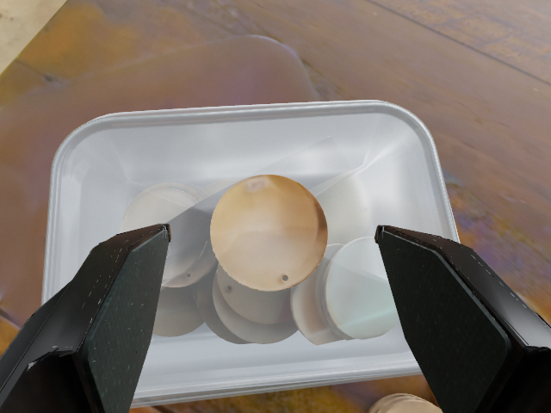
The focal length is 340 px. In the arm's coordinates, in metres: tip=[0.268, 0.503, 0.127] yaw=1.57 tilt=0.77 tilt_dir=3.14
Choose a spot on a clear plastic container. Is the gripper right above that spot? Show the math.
Clear plastic container: pixel (253, 106)
Where the gripper would land: (265, 249)
Gap right in the picture ≈ -0.005 m
Gap up in the picture ≈ 0.069 m
Picture right, in the arm's axes = (cos(yaw), sin(yaw)) = (cos(1.57), sin(1.57)) = (0.001, 1.000)
Picture up, in the arm's axes = (-sin(yaw), cos(yaw)) = (-1.000, 0.001)
Move = gap right · picture right + gap up · picture up = -0.005 · (0.001, 1.000) + 0.069 · (-1.000, 0.001) = (-0.069, -0.005) m
New position = tip + move = (0.268, 0.503) + (-0.069, -0.005) = (0.199, 0.498) m
Length of the move = √((-0.069)² + (-0.005)²) = 0.069 m
Lined up (within 0.02 m)? 0.069 ≥ 0.02, so no
